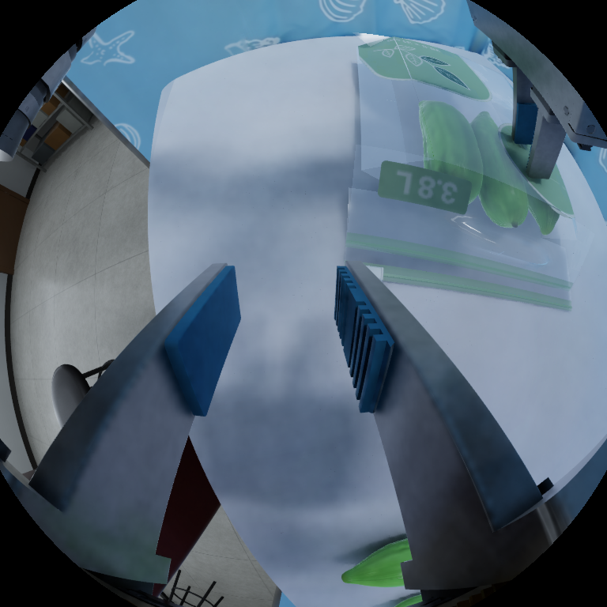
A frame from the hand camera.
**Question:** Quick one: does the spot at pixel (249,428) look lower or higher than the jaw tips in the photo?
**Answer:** In the photo, the spot at pixel (249,428) appears lower than the jaw tips.

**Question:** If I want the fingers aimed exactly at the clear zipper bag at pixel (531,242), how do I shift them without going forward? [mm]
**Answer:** Move 192 mm right and 23 mm up to align with the clear zipper bag.

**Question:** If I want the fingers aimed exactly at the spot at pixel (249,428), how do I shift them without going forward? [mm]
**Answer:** Move 33 mm left and 119 mm down to align with the spot at pixel (249,428).

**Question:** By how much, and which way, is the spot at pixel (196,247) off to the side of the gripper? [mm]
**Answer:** 78 mm left, approximately.

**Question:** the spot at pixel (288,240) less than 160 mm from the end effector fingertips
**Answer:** yes

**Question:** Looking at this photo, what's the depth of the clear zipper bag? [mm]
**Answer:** Estimated at 125 mm.

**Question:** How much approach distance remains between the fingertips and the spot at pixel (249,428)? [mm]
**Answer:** Around 24 mm to go.

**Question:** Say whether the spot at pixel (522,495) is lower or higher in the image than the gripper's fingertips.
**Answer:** The spot at pixel (522,495) is lower in the image.

